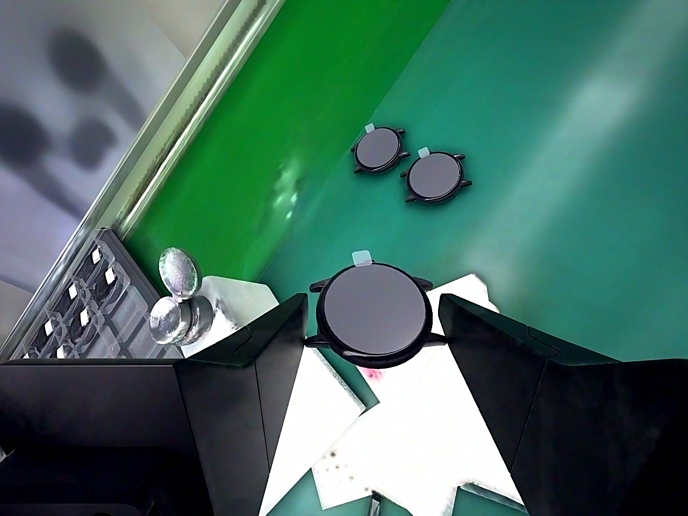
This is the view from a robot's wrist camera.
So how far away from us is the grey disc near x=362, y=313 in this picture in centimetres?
10.1 cm
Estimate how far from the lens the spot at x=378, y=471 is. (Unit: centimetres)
20.0 cm
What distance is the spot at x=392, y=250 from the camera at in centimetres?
23.3 cm
